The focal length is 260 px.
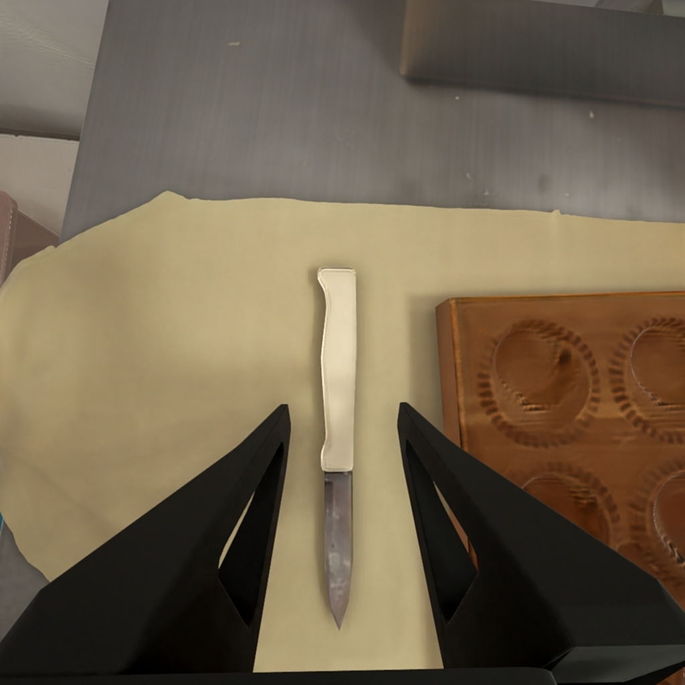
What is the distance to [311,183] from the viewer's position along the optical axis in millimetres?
157

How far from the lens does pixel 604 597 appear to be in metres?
0.035

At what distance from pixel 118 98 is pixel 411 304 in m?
0.219

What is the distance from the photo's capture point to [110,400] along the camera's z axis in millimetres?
139

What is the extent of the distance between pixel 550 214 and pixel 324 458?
192mm

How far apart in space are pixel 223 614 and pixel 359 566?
104 millimetres

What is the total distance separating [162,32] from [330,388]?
0.249 meters

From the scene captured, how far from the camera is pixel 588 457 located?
0.120 meters

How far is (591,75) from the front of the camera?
16.9 cm

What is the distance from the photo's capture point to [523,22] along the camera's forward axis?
0.172 meters

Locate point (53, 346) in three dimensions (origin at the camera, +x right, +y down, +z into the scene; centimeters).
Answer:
(-15.8, 0.2, 14.1)

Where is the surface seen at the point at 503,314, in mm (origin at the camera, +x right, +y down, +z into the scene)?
(78, -13, 126)

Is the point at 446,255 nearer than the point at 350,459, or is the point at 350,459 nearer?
the point at 350,459

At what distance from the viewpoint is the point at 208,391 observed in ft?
0.461

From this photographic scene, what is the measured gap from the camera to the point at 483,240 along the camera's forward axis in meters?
0.153

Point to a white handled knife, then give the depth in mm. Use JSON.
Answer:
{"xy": [342, 370], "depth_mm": 132}
